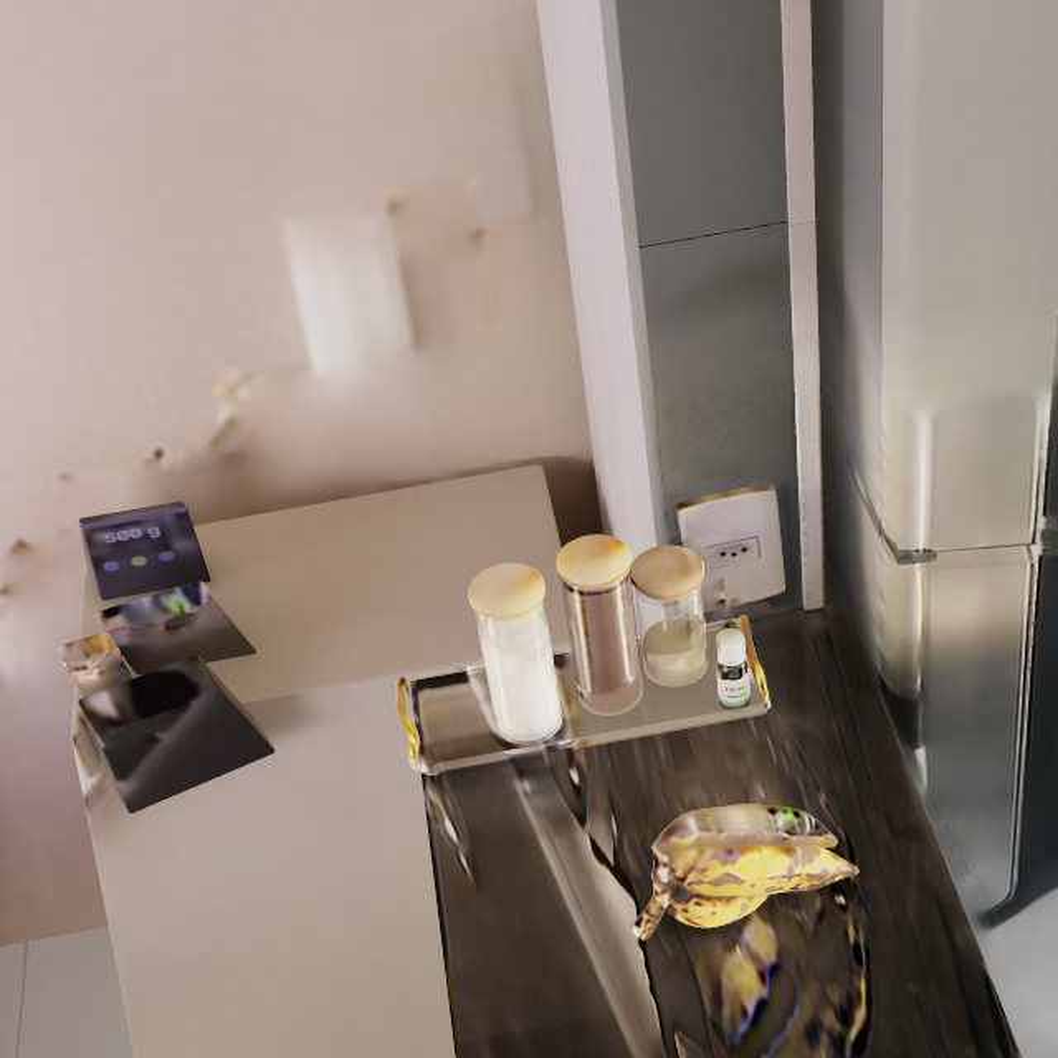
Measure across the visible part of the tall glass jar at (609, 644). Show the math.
Physical span ~ 5.6 cm
Edge pixels: (570, 649), (638, 641)
Apparent span = sqrt((638 - 570)**2 + (649 - 641)**2) = 68 px
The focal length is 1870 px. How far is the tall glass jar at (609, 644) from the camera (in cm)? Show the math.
Depth = focal length * physical span / apparent span = 1870 * 5.6 / 68 = 154.0 cm
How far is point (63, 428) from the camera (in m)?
2.253
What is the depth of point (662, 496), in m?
1.551
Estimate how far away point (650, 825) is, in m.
1.482
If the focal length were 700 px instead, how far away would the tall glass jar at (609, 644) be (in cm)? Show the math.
Depth = focal length * physical span / apparent span = 700 * 5.6 / 68 = 57.6 cm
